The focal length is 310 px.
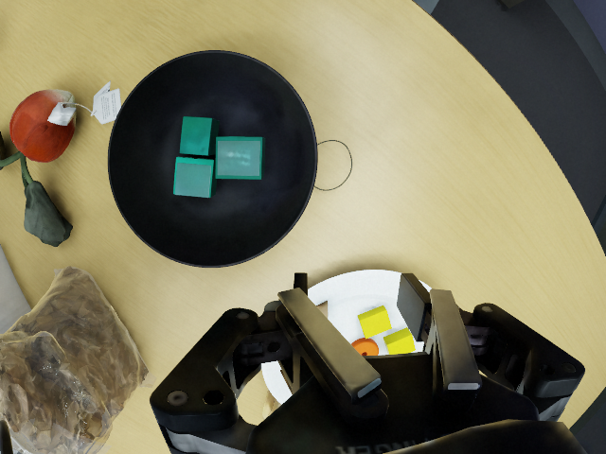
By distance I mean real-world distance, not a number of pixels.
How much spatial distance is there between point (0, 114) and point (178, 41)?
273mm

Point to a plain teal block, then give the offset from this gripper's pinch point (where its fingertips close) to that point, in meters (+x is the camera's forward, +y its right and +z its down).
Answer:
(198, 135), offset (0.070, -0.114, -0.109)

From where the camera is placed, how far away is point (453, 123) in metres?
0.29

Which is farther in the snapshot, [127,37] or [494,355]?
[127,37]

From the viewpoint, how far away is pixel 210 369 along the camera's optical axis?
82mm

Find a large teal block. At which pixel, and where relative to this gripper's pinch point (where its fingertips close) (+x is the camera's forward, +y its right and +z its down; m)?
(247, 155), offset (0.083, -0.074, -0.093)

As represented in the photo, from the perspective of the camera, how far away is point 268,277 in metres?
0.32

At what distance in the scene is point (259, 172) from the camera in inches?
10.08

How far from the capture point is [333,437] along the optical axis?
0.202 ft

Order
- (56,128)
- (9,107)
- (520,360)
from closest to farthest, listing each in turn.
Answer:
(520,360) → (56,128) → (9,107)

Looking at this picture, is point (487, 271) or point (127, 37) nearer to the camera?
point (127, 37)

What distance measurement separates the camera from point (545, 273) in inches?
13.51

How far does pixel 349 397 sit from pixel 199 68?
9.87 inches

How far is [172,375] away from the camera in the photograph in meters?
0.08

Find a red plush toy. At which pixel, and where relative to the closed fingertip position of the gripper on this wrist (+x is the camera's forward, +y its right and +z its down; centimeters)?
(40,114), offset (3.0, -27.0, -13.7)

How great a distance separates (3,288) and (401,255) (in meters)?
0.50

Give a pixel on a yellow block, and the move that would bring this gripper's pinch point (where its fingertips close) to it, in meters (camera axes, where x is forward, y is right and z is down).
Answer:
(371, 320), offset (0.150, 0.046, 0.067)

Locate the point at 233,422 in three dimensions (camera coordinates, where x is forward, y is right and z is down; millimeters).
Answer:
(70, -19, 52)

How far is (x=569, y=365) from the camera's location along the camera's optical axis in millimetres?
70

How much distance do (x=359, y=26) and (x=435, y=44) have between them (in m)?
0.08

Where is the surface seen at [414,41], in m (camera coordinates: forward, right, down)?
(0.267, 0.115, -0.192)
